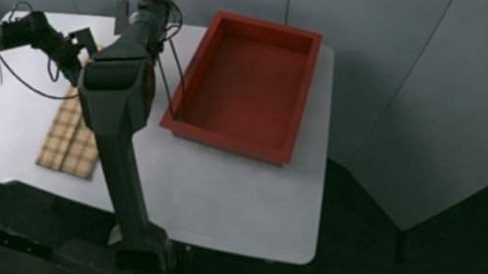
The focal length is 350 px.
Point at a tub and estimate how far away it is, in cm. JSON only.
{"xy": [246, 64], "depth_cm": 92.5}
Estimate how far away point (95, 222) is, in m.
1.39
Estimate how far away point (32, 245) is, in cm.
56.7
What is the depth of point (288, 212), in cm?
73.2
